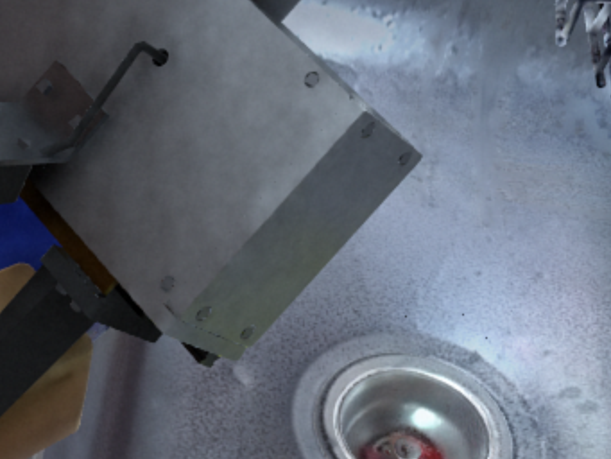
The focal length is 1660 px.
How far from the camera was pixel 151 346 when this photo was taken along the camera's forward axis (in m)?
0.80

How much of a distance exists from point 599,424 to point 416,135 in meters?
0.22

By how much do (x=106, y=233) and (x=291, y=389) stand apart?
0.35 meters

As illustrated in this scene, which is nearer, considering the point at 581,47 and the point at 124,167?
the point at 124,167

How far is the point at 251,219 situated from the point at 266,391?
0.36 m

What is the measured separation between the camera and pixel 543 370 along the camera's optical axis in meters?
0.85

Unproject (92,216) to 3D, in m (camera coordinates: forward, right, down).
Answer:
(0.473, -0.061, -0.004)

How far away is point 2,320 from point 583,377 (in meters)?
0.43

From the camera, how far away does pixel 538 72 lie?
0.99 meters

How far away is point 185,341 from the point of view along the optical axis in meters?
0.46

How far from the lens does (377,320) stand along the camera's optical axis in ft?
2.81

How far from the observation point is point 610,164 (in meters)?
0.97

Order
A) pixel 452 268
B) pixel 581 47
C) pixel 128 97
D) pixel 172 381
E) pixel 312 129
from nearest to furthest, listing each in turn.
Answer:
pixel 312 129 < pixel 128 97 < pixel 172 381 < pixel 452 268 < pixel 581 47

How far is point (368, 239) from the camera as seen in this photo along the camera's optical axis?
0.90 metres

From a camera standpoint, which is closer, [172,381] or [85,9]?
[85,9]

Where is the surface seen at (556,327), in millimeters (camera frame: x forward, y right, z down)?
(871, 132, 51)

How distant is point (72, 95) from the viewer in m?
0.48
